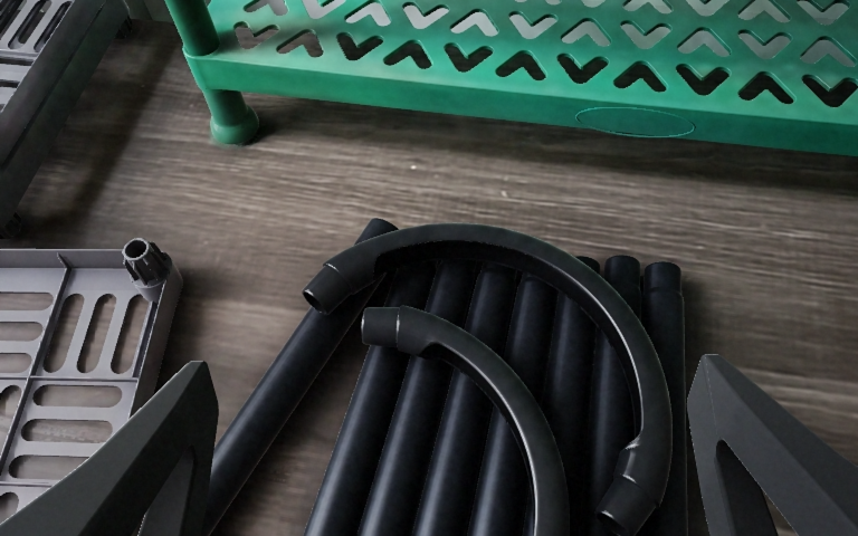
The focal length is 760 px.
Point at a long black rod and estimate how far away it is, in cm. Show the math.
Pixel: (389, 498)
Edge pixels: (384, 443), (430, 457)
Span in pixels = sqrt((430 - 384)^2 + (457 - 443)^2) = 48 px
True span ≈ 2.3 cm
Distance from the camera = focal length * true span / span in pixels = 760 * 2.3 / 48 = 36.4 cm
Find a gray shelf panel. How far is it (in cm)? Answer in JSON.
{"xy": [59, 53], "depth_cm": 48.5}
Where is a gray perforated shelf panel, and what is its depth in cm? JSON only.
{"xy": [64, 273], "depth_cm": 44.7}
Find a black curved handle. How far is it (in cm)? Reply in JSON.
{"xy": [439, 338], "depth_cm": 36.3}
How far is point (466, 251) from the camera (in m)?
0.410
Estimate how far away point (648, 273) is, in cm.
40.5
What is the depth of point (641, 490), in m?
0.320
